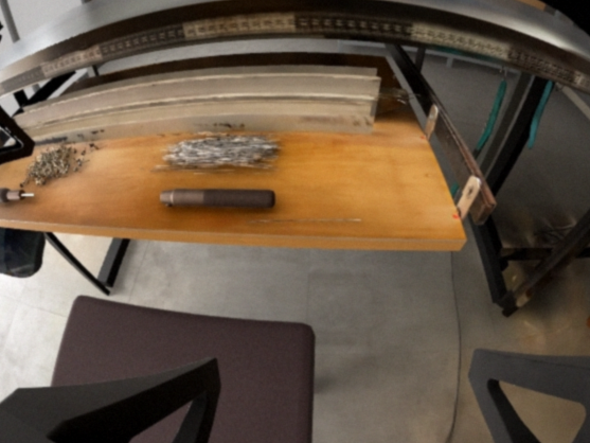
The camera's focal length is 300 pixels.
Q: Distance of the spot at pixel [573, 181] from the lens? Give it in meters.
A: 1.181 m.
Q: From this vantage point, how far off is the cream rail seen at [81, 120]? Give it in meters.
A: 0.292 m.
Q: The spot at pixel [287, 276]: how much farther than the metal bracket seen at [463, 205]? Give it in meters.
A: 0.742 m.
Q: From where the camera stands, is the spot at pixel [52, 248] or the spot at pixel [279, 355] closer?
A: The spot at pixel [279, 355].
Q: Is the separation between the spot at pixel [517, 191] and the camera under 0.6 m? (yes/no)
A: No.
